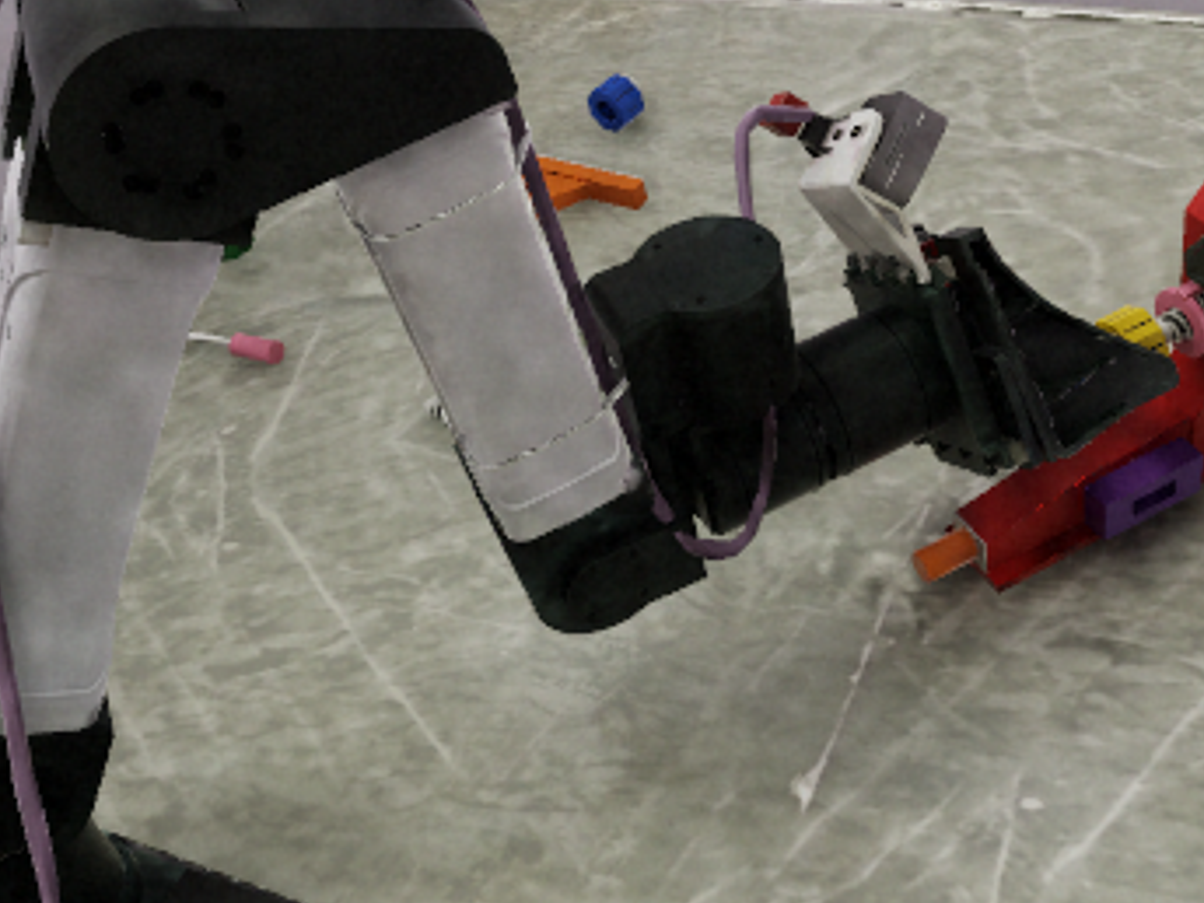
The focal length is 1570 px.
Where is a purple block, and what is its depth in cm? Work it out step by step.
Position in the image: (1167, 467)
Endpoints: (1085, 518), (1203, 455)
Span in pixels = sqrt((1203 - 1085)^2 + (518 - 455)^2) = 134 px
Physical span: about 5.9 cm
Distance from the camera = focal length * physical span / span in pixels = 1570 * 5.9 / 134 = 69.1 cm
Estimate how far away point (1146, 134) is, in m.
0.938
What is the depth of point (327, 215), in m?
1.015
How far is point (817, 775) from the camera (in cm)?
64.5
